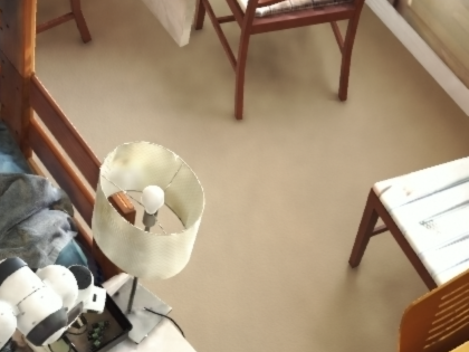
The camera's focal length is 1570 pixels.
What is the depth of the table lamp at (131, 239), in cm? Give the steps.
Actual size ≈ 26.1 cm
Opposite edges: (91, 228), (189, 256)
Size in pixels = √((189 − 91)² + (256 − 228)²) = 102 px
Distance = focal length × actual size ÷ size in pixels = 1570 × 26.1 ÷ 102 = 401.7 cm
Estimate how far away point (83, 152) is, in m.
4.290
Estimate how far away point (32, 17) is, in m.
4.176
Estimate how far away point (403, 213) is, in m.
4.869
